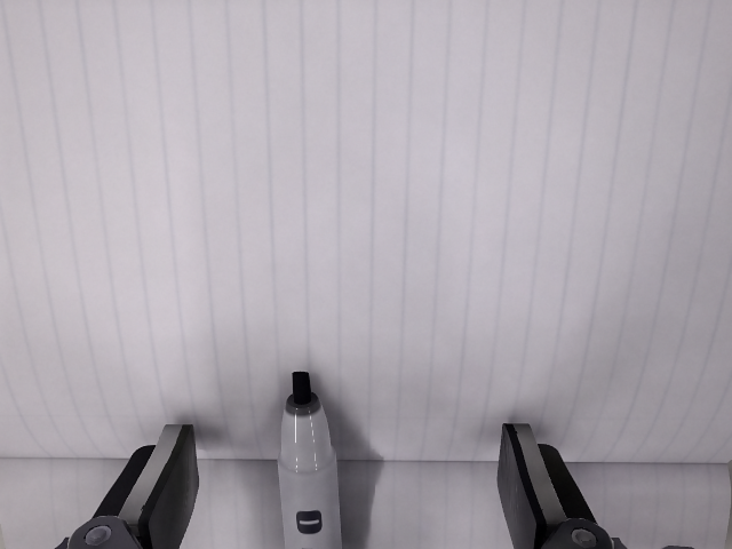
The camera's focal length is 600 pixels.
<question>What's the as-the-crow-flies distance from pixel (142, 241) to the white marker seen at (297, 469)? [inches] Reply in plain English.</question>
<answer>The segment joining pixel (142, 241) and the white marker seen at (297, 469) has a length of 2.8 in.</answer>
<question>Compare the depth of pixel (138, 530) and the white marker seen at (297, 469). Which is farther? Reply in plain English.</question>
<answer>For pixel (138, 530) versus the white marker seen at (297, 469), the deeper object is the white marker seen at (297, 469).</answer>
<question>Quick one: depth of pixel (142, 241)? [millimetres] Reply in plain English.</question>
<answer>Pixel (142, 241) sits 146 mm from the camera.</answer>
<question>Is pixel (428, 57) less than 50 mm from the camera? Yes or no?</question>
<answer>no</answer>
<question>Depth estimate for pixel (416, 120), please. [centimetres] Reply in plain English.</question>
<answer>The z-distance from the camera to pixel (416, 120) is 13.8 cm.</answer>
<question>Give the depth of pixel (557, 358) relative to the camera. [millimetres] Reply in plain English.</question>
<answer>Pixel (557, 358) has a depth from the camera of 158 mm.</answer>
